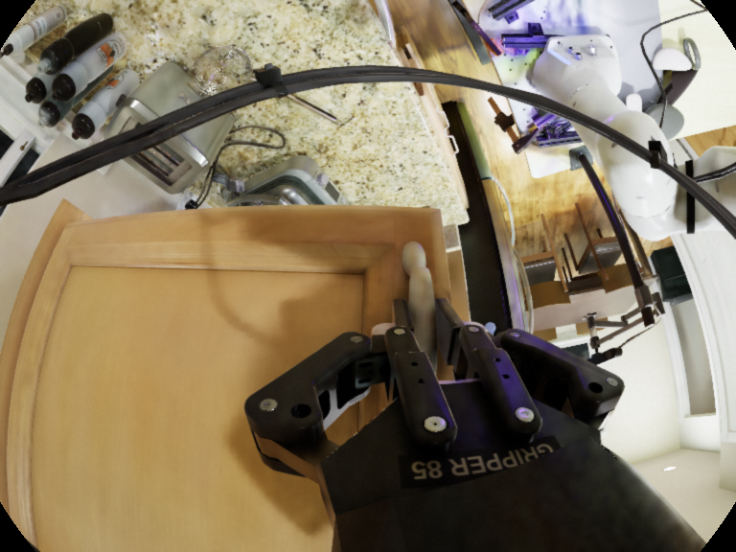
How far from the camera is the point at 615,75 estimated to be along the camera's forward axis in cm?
33.4

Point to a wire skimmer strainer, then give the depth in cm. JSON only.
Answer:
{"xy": [241, 53], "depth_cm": 46.9}

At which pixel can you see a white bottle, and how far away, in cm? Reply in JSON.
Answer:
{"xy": [115, 54], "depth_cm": 35.6}

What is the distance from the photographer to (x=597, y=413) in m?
0.072

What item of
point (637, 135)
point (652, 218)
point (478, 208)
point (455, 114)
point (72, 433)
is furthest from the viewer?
point (455, 114)

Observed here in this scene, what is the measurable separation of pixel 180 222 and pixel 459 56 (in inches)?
61.31

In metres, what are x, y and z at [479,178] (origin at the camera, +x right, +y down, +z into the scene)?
(0.453, -0.395, 1.107)

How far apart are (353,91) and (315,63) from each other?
0.110 m

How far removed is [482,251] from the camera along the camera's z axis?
37.93 inches

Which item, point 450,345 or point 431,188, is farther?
point 431,188

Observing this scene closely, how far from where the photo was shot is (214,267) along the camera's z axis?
20.3 cm

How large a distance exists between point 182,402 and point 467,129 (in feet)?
4.857

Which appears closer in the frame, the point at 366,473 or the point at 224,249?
the point at 366,473

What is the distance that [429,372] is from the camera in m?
0.087

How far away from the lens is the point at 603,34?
33.1 cm

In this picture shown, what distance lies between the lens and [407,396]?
76 mm

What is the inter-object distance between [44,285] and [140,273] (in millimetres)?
159

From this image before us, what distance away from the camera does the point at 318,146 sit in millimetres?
739

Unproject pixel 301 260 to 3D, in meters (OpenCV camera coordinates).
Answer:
(-0.046, -0.011, 0.202)
